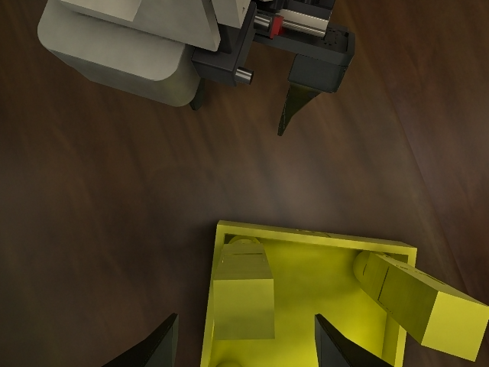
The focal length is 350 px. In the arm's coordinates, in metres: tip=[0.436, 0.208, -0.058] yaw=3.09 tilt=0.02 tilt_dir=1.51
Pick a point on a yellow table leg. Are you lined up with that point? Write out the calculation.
Yellow table leg: at (396, 283)
Spot straight below the gripper: (247, 331)
Gap right in the picture ≈ 0.099 m
Gap up in the picture ≈ 0.008 m
Picture right, in the arm's axes = (cos(yaw), sin(yaw)) = (cos(3.09), sin(3.09)) = (-0.999, 0.052)
Picture up, in the arm's axes = (-sin(yaw), cos(yaw)) = (-0.052, -0.999)
Move = gap right × picture right + gap up × picture up = 0.099 × (-0.999, 0.052) + 0.008 × (-0.052, -0.999) = (-0.099, -0.003) m
Goal = tip + move = (0.436, 0.208) + (-0.099, -0.003) = (0.337, 0.205) m
Length of the move = √((-0.099)² + (-0.003)²) = 0.099 m
Lined up (within 0.02 m)? 0.099 ≥ 0.02, so no
